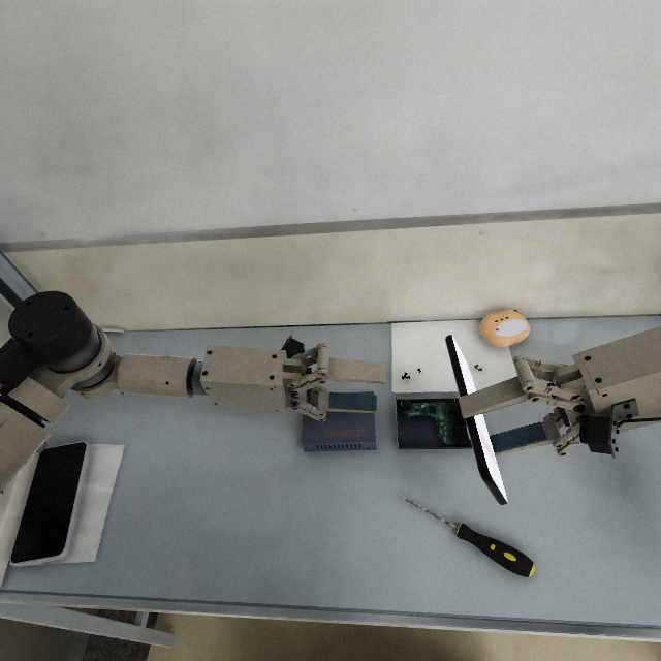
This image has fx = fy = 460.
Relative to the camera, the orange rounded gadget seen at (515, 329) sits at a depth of 25.3 inches.
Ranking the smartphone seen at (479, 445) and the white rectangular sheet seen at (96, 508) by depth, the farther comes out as the white rectangular sheet.
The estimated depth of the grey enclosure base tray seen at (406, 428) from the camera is 23.7 inches.
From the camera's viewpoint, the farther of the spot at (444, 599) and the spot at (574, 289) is the spot at (574, 289).
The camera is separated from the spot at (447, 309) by 27.0 inches.
